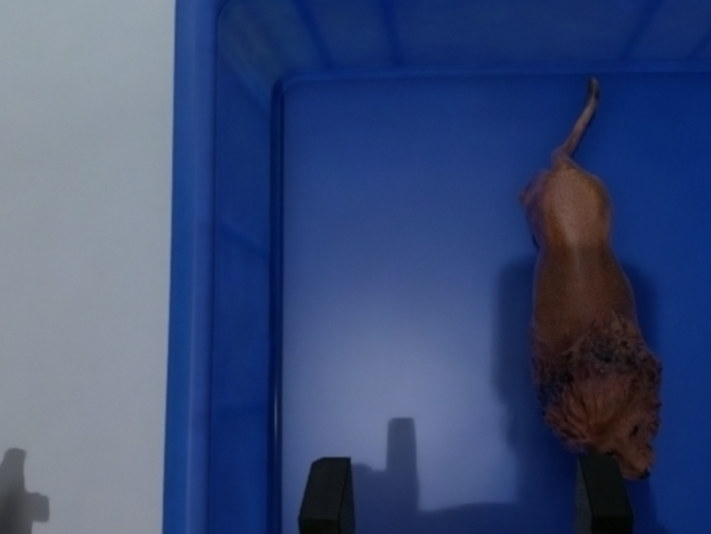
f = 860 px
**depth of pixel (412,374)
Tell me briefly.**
The distance between the lens and pixel (412,374) is 27.8 cm.

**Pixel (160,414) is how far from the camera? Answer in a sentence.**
Relative to the camera, pixel (160,414) sits at a depth of 28.9 cm.

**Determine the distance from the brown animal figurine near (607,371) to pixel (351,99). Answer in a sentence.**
The segment joining the brown animal figurine near (607,371) and pixel (351,99) has a length of 13.6 cm.

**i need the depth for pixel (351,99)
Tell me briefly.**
Pixel (351,99) is at a depth of 29.2 cm.

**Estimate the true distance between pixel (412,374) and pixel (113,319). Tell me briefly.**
The straight-line distance between pixel (412,374) and pixel (113,319) is 10.0 cm.

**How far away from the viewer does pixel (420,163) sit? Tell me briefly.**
Pixel (420,163) has a depth from the camera of 28.6 cm.

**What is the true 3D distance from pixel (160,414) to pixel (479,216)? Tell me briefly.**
Straight-line distance, pixel (160,414) to pixel (479,216): 12.1 cm.

